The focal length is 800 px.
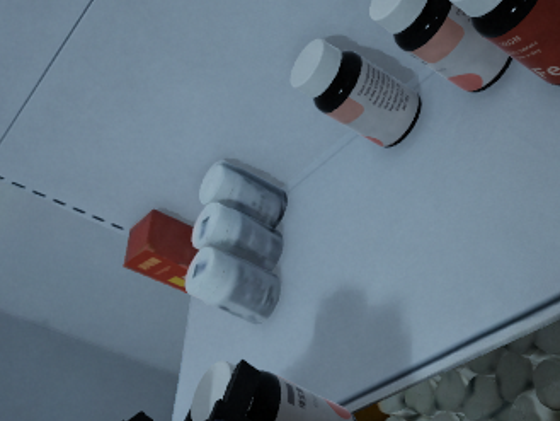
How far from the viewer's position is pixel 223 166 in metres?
0.824

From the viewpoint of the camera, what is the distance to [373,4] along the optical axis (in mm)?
624

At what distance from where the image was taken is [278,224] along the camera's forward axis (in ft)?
2.785

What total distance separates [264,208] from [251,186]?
28 millimetres

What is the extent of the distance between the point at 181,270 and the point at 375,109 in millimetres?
325

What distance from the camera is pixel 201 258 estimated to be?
2.527 ft

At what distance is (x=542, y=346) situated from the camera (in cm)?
89.9

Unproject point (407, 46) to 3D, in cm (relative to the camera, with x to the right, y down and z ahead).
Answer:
(9.8, -12.6, 61.9)

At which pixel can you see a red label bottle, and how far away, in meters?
(531, 17), 0.521 meters

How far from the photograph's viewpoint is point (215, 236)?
783 mm

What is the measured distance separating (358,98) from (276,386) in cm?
26.8

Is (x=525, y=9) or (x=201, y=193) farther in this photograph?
(x=201, y=193)

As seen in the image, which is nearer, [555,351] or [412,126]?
[412,126]

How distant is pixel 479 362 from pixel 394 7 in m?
0.526

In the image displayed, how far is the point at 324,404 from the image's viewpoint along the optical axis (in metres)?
0.553

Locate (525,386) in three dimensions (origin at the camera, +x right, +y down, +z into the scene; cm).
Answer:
(27.3, 19.6, 90.0)

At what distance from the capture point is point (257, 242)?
2.628 feet

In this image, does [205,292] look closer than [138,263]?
Yes

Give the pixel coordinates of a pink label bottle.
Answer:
[365, 92]
